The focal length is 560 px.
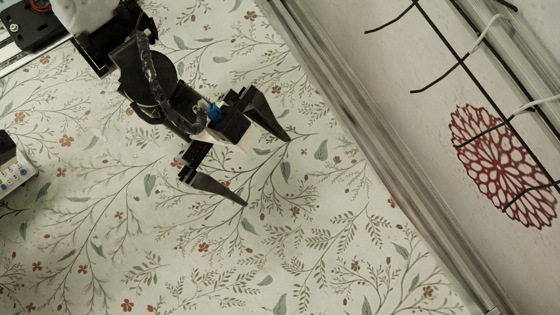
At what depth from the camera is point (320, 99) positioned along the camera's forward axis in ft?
2.737

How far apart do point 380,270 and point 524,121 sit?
0.319 metres

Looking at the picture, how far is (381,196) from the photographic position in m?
0.809

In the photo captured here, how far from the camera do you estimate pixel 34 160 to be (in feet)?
2.632

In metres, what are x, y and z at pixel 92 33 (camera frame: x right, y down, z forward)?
(-0.202, -0.134, 0.607)

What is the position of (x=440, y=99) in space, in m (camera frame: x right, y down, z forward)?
(0.198, -0.072, 0.695)

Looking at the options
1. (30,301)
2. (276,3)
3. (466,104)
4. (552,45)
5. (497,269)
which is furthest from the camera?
(276,3)

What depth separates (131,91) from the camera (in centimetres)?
56.9

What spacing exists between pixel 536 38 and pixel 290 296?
1.547 feet

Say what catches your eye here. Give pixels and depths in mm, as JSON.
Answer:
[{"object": "black wire rack", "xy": [450, 48], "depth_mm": 507}]

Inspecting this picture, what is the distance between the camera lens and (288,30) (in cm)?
88.0

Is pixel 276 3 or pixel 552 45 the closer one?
pixel 552 45

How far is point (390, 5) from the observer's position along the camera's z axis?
0.669 m

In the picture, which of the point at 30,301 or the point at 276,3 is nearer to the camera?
the point at 30,301

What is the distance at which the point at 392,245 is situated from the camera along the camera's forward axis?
31.30 inches

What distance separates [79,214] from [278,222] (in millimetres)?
280

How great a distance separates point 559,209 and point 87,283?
59.8 centimetres

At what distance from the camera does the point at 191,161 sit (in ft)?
2.129
